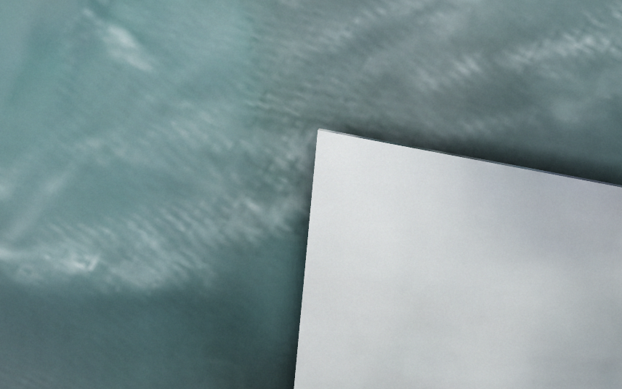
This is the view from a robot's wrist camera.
1. So how far away from us is the spot at pixel (482, 205) in this picture in metres?
approximately 0.133 m
2. What's the range from the camera to the spot at pixel (408, 146) in metres?
approximately 0.133 m
3. If you stretched a string from the spot at pixel (509, 254) straight to the spot at pixel (401, 339), how long would it be in metres?
approximately 0.022 m
4. Is the spot at pixel (541, 223) in excess of 0.17 m from the lens? True or false?
false
5. Depth to the spot at pixel (509, 254), please. Give it in metres.
approximately 0.134 m
6. Camera distance of the spot at pixel (401, 339) in metres?
approximately 0.140 m
